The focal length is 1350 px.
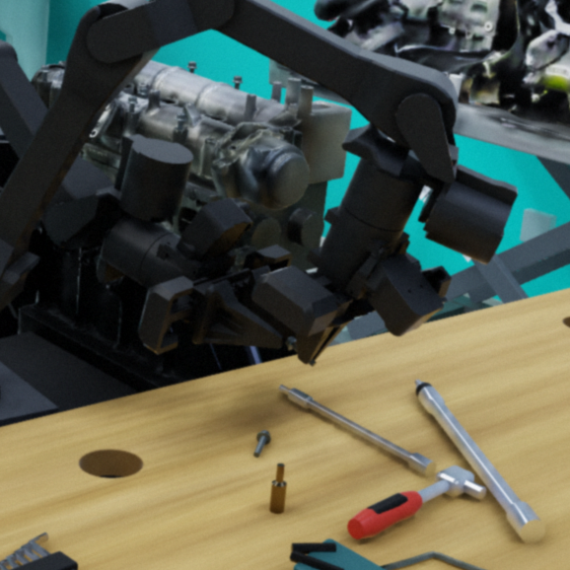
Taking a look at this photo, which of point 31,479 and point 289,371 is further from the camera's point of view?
point 289,371

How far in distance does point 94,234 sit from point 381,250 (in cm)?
31.8

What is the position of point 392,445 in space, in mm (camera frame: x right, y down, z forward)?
(94, 140, 1177)

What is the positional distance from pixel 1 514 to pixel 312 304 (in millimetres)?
289

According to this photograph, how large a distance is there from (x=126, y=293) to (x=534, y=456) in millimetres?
584

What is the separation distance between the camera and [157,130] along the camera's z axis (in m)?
1.494

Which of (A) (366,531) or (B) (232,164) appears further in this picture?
(B) (232,164)

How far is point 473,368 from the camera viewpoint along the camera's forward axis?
54.79 inches

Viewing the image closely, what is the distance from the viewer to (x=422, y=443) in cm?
121.0

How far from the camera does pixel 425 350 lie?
142.8cm

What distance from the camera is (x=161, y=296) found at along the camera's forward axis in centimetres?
114.8

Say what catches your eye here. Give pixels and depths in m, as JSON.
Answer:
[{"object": "small brown socket", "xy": [279, 501], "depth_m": 1.061}, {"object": "red-handled ratchet", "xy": [396, 508], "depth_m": 1.051}, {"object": "silver socket extension bar", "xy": [413, 462], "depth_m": 1.152}, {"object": "small bent allen key", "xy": [408, 563], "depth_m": 1.001}]

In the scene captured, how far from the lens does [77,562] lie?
97.2cm

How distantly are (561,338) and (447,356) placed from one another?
15.9 cm

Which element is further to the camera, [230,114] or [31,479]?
[230,114]

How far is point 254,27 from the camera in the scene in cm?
106.5

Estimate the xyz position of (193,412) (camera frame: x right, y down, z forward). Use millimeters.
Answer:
(-83, 117, 1232)

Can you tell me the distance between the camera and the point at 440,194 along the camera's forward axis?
42.48 inches
